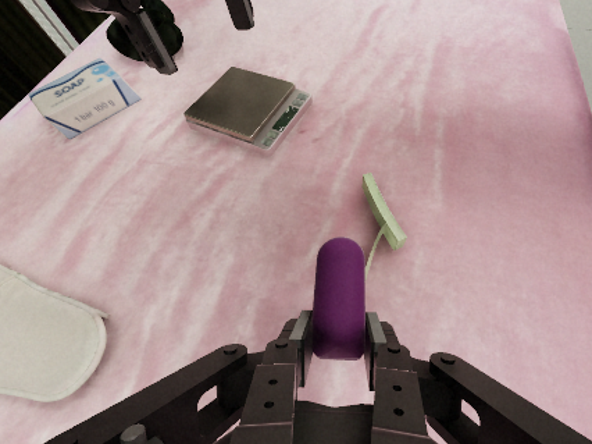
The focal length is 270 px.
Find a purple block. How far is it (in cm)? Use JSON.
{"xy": [348, 313], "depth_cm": 12.3}
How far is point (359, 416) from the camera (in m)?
0.072
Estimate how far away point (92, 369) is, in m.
0.194
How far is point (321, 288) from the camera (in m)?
0.131
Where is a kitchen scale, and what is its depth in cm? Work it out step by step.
Pixel: (260, 116)
Edge pixels: (204, 92), (295, 125)
Size in pixels = sqrt((295 - 204)**2 + (125 - 92)**2) = 97 px
Actual size ~ 11.9 cm
Depth = focal length * actual size / size in pixels = 270 * 11.9 / 97 = 33.1 cm
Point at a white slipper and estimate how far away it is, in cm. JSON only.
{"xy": [50, 330], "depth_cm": 21.8}
